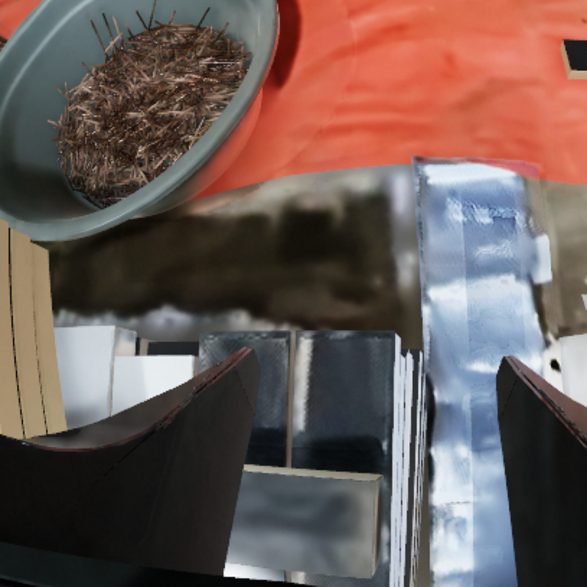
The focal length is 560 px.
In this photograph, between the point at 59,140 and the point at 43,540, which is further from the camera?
the point at 59,140

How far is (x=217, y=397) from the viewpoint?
122mm

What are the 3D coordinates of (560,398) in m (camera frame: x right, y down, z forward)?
(0.053, 0.020, 0.102)

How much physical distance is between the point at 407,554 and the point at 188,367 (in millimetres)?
191

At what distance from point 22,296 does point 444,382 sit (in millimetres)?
299

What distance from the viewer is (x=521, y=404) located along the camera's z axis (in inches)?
4.63

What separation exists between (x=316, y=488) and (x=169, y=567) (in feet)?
0.387

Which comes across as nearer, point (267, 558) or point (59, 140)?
point (267, 558)

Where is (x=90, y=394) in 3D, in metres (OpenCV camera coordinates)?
(-0.104, 0.047, 0.269)

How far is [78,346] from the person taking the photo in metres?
0.277

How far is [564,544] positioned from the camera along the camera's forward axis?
0.273 ft

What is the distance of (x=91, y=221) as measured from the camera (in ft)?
1.350

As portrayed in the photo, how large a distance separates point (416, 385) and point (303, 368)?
136 mm

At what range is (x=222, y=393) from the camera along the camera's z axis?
12.6cm

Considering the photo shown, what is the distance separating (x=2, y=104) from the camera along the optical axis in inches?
19.90

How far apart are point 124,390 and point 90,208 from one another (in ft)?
1.057

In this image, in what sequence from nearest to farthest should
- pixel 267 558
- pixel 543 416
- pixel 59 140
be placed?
1. pixel 543 416
2. pixel 267 558
3. pixel 59 140

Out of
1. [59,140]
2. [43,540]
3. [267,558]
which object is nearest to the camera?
[43,540]

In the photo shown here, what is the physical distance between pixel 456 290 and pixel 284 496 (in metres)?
0.271

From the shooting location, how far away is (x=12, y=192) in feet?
1.561

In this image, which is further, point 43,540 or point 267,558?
point 267,558

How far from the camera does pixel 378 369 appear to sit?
0.234m

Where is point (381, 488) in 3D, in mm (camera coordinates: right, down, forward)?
(35, 79, 216)
